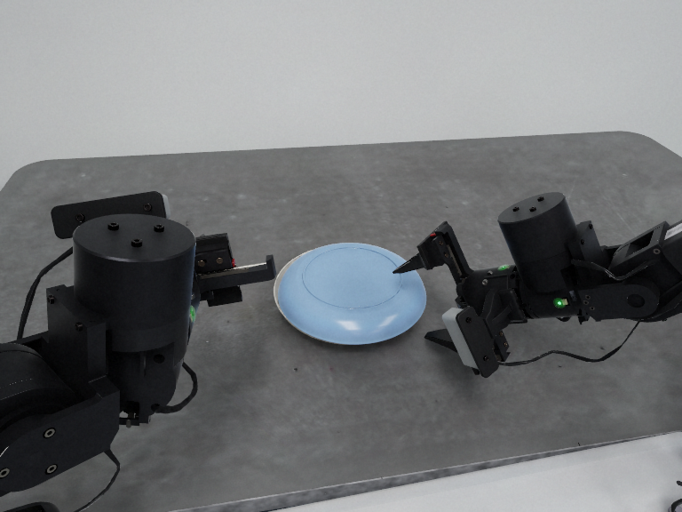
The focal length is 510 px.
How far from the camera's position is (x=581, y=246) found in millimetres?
437

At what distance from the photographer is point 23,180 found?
3.125 feet

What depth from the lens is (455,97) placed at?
3.628ft

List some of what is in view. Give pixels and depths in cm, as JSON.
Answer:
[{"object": "blue plate", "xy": [366, 308], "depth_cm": 60.9}]

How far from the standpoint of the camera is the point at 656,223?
894mm

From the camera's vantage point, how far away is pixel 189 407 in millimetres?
559

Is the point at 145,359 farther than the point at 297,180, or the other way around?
the point at 297,180

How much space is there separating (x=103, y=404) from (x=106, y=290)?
58 mm

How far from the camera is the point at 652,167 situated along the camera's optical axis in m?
1.073

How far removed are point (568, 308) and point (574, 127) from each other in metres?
0.891

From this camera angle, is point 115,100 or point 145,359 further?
point 115,100

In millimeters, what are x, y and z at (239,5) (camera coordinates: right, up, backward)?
(-184, 454, -925)

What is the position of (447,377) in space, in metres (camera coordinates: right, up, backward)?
(0.126, -0.143, -0.603)

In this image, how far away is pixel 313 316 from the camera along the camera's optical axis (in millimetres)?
608

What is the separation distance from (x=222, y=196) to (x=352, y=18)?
42.0 cm

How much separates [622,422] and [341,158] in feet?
2.319

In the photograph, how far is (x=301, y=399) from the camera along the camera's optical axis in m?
0.572

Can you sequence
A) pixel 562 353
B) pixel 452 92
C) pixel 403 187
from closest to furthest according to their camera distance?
pixel 562 353 < pixel 403 187 < pixel 452 92
